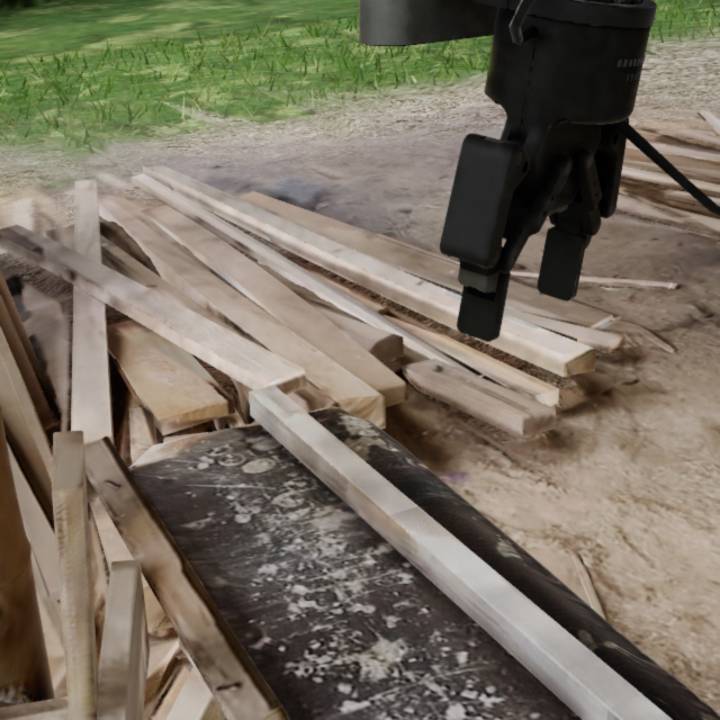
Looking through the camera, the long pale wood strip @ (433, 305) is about 264 cm away.
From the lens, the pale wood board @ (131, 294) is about 247 cm away.
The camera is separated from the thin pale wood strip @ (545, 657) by 75 cm.
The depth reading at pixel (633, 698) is 71 cm.
